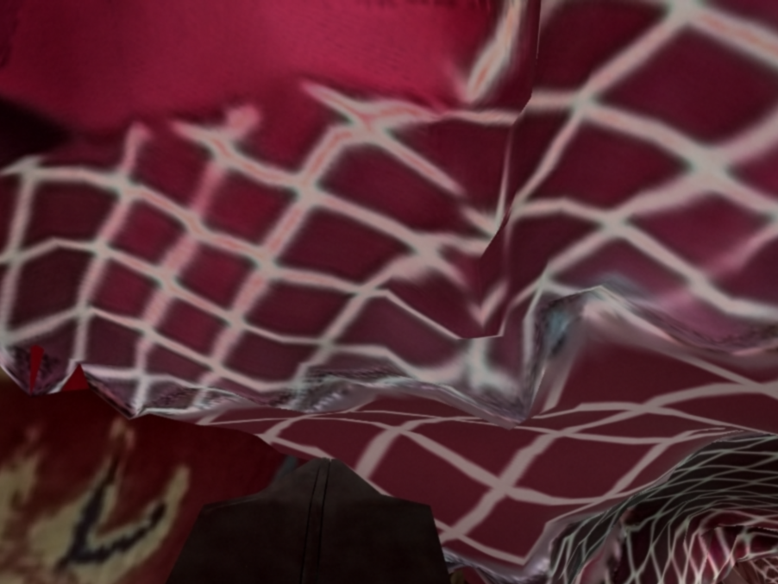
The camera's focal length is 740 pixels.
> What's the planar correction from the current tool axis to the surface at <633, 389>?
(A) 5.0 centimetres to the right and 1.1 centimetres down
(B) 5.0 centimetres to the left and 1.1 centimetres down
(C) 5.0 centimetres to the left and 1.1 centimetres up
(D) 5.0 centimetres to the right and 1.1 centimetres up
D
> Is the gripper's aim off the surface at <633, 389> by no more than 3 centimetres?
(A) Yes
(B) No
B
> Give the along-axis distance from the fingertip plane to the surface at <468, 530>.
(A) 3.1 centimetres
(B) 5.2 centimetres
B
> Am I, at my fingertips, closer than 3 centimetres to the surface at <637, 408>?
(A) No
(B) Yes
A
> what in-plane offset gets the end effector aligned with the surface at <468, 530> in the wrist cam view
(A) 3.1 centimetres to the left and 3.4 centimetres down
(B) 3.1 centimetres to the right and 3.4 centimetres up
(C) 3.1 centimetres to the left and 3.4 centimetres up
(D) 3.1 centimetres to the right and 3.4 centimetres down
D
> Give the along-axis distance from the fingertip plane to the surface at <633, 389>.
0.7 centimetres
